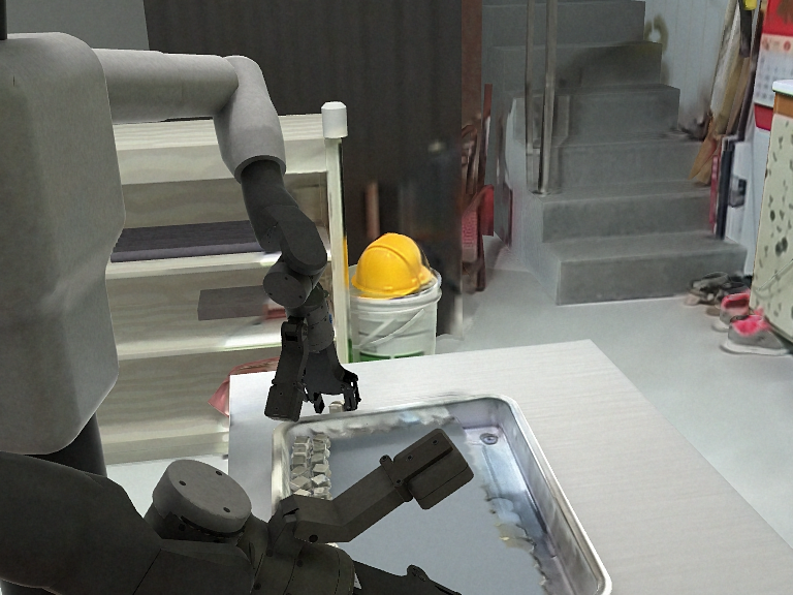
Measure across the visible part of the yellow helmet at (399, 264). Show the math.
Actual span ≈ 21.5 cm
Endpoints: (357, 264), (429, 264)
Span in pixels = 429 − 357 = 72 px
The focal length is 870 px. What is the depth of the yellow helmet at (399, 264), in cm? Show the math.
Depth = focal length × actual span / span in pixels = 870 × 21.5 / 72 = 259.8 cm
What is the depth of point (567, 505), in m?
0.992
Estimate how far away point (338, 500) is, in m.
0.591
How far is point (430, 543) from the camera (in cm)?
101.5
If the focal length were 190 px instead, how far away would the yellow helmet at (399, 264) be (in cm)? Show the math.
Depth = focal length × actual span / span in pixels = 190 × 21.5 / 72 = 56.7 cm
